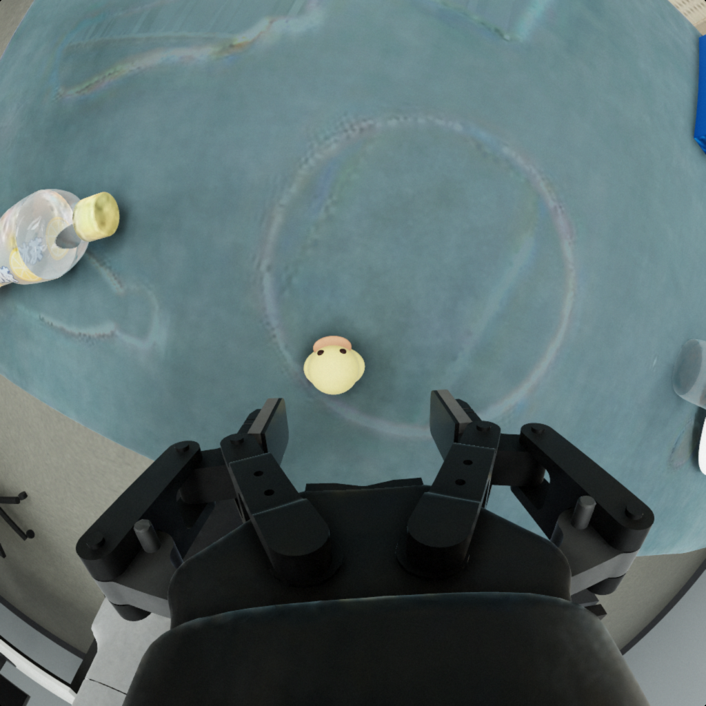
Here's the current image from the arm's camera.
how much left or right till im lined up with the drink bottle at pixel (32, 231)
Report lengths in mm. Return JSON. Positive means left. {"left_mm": 200}
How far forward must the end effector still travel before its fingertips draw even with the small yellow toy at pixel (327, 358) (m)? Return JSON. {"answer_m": 0.043}
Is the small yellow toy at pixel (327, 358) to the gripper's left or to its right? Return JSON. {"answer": "left"}
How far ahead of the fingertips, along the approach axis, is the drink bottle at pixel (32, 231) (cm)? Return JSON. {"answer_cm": 1.2}
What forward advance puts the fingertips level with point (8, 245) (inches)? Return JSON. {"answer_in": 0.3}
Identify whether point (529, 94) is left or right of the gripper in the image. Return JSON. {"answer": "right"}
